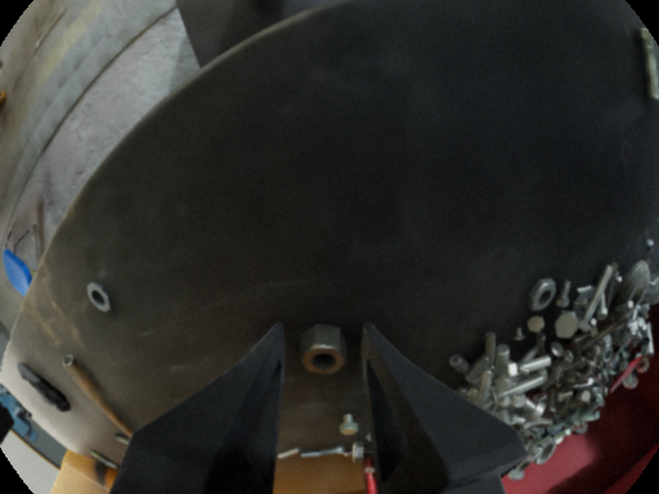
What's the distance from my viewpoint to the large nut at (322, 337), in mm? It's roughly 100 mm from the lens.
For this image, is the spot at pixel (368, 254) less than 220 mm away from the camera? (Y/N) Y.
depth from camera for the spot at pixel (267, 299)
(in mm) Somewhere near 102 mm.
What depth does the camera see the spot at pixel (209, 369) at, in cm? 12.3 cm, roughly.
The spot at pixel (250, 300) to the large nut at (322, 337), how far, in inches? Just about 1.3 in.
